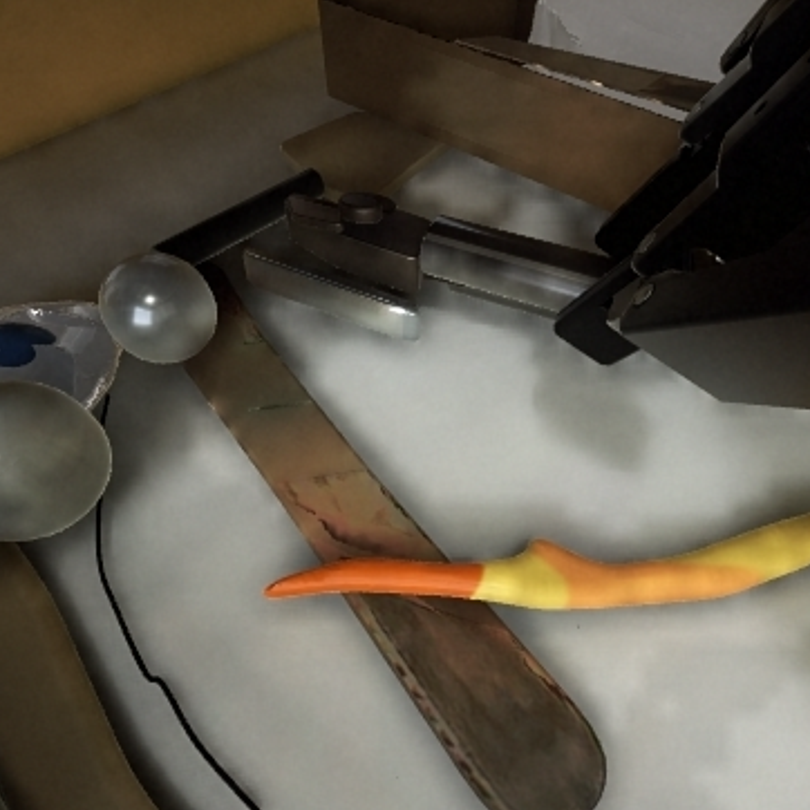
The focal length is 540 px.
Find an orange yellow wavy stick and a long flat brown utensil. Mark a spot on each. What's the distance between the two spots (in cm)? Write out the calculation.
Orange yellow wavy stick: at (564, 578), depth ≈ 13.4 cm
Long flat brown utensil: at (504, 732), depth ≈ 12.1 cm
Difference across the image ≈ 3.5 cm
Depth difference = 13.4 − 12.1 = 1.3 cm
Total distance = √(difference across the image² + depth difference²) = √(3.5² + 1.3²) = 3.7 cm
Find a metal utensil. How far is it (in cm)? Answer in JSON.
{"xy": [417, 256], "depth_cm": 18.2}
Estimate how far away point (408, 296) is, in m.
0.212
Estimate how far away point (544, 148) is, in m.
0.225
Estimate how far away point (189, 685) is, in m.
0.134
